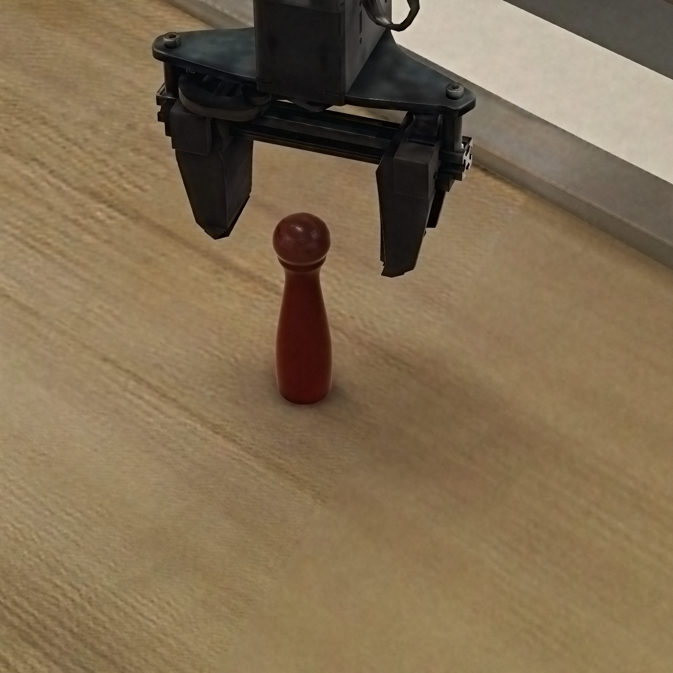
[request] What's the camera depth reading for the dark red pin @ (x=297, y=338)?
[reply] Roughly 76.6 centimeters from the viewpoint.
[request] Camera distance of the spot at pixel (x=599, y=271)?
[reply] Somewhere near 83.8 centimeters.
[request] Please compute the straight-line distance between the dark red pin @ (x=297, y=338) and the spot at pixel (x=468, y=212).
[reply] Looks like 12.4 centimeters.
